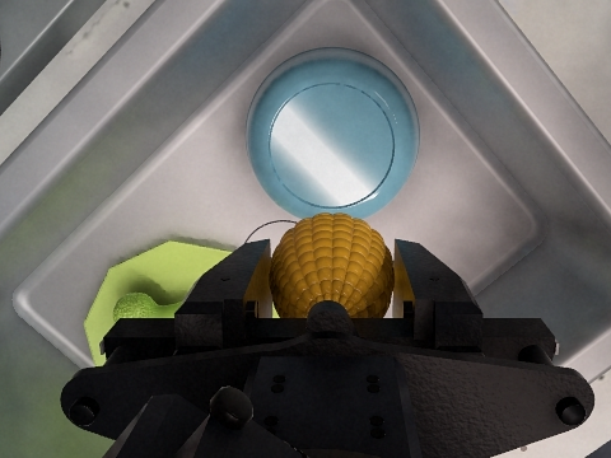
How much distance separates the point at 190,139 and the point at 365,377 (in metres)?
0.180

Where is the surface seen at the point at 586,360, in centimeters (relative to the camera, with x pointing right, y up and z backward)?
(10.0, -4.7, -20.0)

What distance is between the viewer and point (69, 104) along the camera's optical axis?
0.185m

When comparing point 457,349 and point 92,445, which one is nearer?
point 457,349

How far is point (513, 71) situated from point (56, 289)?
223 mm

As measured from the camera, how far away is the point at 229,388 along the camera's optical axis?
57 millimetres

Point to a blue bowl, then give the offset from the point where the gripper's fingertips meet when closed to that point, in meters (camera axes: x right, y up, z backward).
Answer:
[295,135], offset (-0.012, 0.051, -0.049)

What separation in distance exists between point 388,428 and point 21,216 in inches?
6.27

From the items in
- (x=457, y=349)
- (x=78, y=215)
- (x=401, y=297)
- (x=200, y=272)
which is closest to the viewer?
(x=457, y=349)

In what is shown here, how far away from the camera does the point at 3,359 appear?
0.856ft

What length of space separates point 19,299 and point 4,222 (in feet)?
0.321

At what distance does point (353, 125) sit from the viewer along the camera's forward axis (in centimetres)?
22.3

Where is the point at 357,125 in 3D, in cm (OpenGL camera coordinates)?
(2.0, 4.0, -22.3)

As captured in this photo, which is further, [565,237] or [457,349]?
[565,237]

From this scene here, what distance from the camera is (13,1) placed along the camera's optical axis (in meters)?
0.163

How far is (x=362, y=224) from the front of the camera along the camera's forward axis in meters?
0.167

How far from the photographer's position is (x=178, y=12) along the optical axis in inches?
6.90

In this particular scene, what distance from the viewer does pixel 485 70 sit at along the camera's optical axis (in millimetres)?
176
